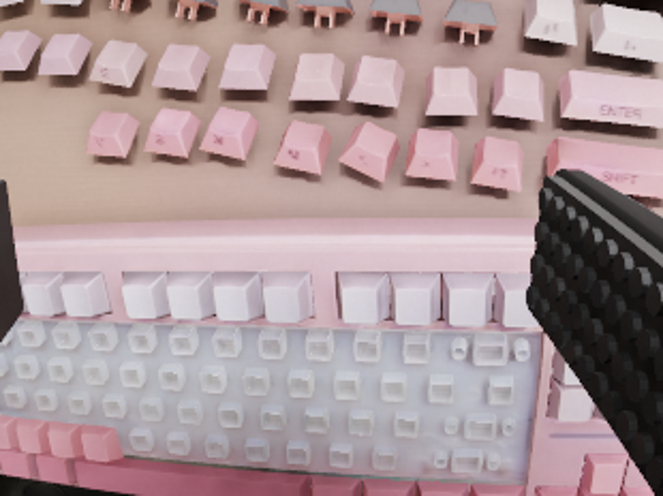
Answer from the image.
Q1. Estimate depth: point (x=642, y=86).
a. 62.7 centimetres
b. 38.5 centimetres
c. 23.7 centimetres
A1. c

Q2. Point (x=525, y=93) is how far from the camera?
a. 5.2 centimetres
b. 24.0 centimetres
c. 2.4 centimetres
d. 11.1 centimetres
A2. b

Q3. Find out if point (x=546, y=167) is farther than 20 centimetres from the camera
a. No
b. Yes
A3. b

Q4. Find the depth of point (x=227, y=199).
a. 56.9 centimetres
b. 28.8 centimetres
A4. b

